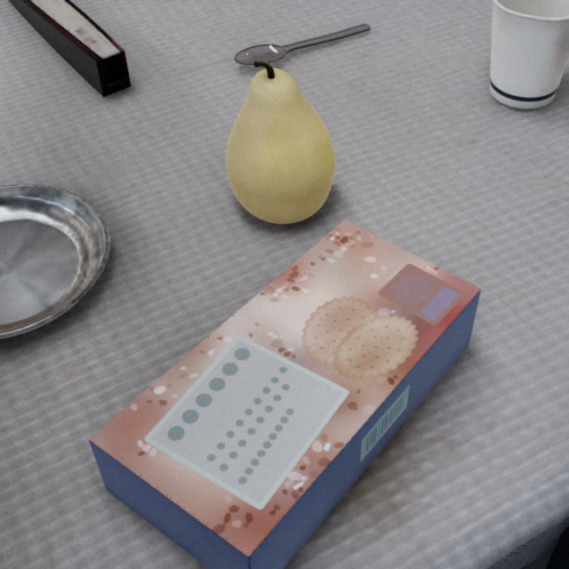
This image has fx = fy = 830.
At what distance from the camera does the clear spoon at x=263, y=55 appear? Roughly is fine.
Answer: 72 cm
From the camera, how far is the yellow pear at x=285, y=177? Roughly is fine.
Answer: 53 cm
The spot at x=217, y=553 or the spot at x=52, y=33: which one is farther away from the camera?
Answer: The spot at x=52, y=33
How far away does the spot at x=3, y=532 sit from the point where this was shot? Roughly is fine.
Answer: 42 cm
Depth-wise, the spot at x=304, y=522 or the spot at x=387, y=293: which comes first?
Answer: The spot at x=304, y=522
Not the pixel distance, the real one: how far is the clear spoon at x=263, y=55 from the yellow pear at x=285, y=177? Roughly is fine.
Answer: 23 cm
